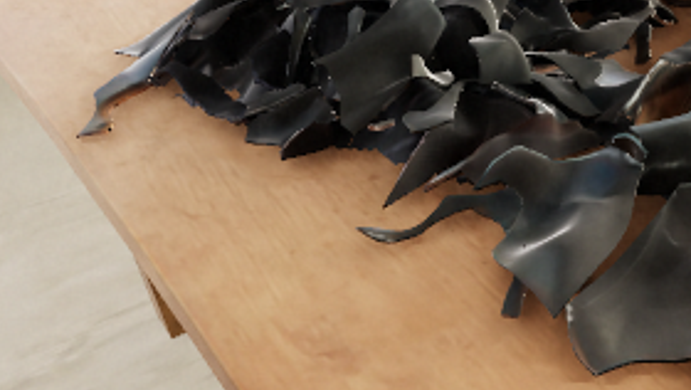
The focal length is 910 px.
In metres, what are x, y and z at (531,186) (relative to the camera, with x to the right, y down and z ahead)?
(0.064, -0.003, 0.305)

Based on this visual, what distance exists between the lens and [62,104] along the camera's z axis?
0.433 metres

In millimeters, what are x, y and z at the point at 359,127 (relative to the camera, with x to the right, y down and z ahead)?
(6, -26, 350)

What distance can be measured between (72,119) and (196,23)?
0.068m

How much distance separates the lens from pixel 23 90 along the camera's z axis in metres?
0.454

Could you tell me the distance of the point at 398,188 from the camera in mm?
333

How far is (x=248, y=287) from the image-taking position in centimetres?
30.8

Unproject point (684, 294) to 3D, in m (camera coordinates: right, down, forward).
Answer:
(0.104, 0.031, 0.266)

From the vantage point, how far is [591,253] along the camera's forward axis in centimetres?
27.1

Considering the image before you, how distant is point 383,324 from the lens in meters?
0.283

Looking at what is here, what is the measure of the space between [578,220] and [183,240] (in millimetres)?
140

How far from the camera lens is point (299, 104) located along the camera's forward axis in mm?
377

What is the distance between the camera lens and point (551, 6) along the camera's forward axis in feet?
1.322

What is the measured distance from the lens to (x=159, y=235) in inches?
13.39
